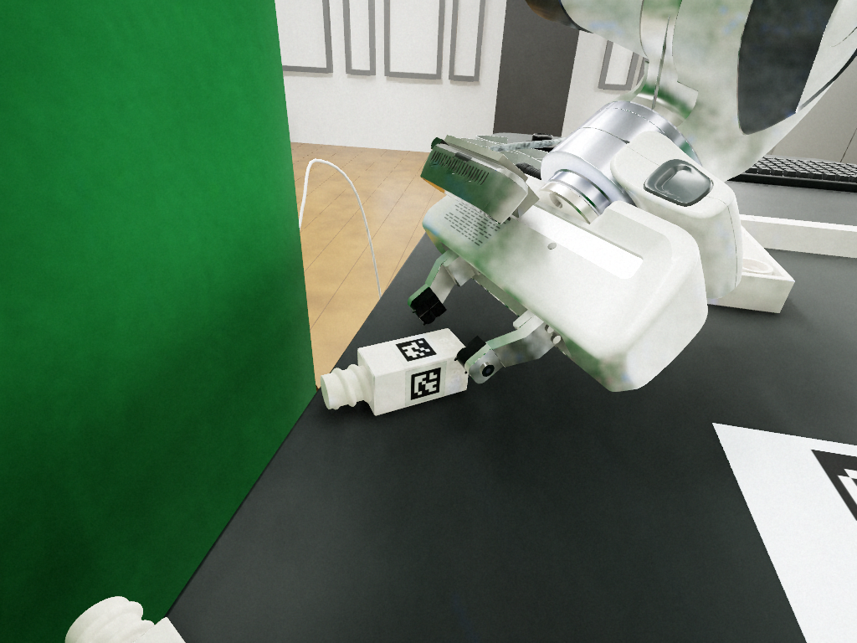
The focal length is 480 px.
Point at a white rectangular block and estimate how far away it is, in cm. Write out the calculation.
Pixel: (426, 356)
Edge pixels: (387, 341), (402, 408)
Size in pixels = sqrt((402 - 387)**2 + (408 - 341)**2) = 69 px
Actual size ~ 4.2 cm
Depth = focal length * actual size / size in pixels = 480 * 4.2 / 69 = 29.2 cm
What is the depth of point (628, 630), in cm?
18.7
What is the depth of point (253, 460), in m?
0.79
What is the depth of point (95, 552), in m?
0.49
